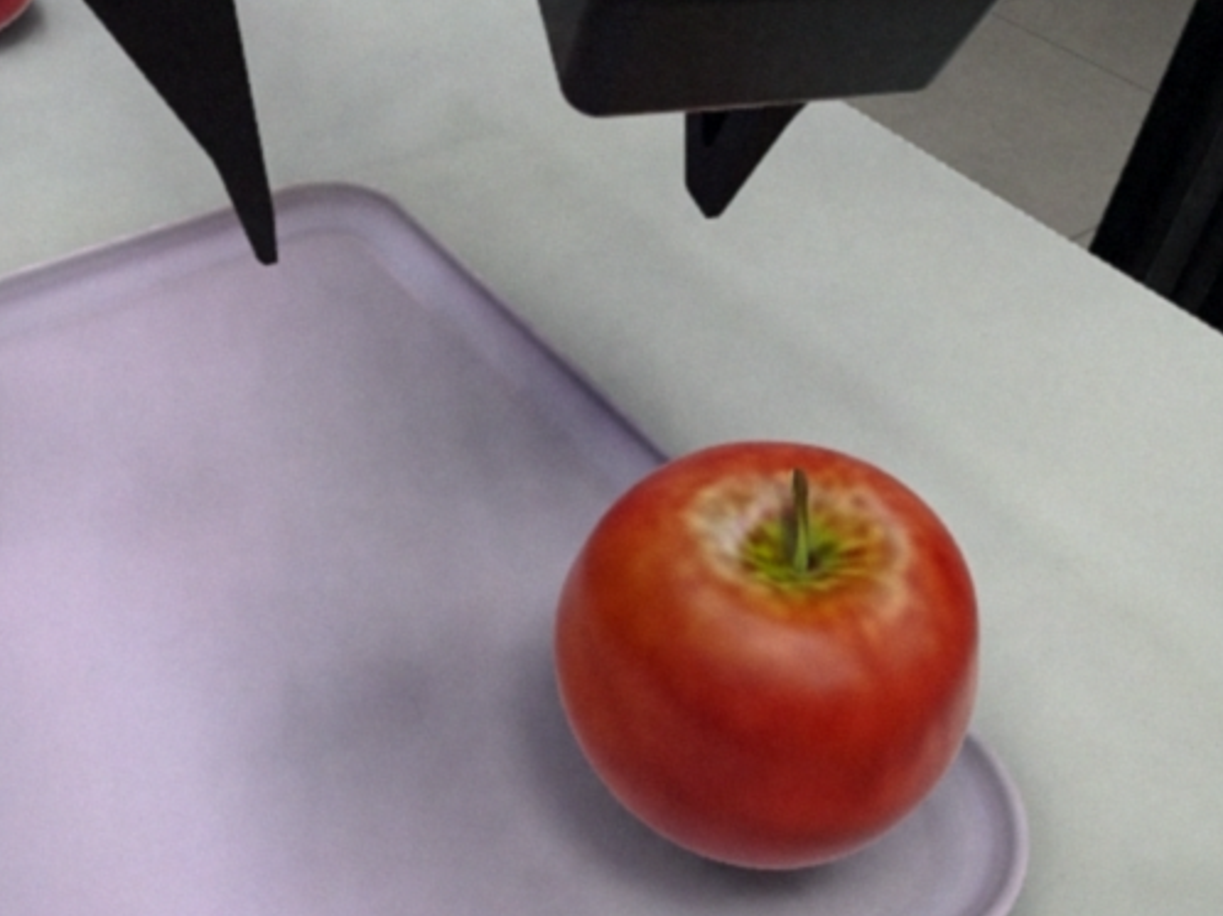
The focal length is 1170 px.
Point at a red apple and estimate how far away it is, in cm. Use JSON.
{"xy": [777, 691], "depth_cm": 19.7}
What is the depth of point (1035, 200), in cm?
184.0
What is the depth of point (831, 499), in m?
0.23
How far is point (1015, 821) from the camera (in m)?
0.24
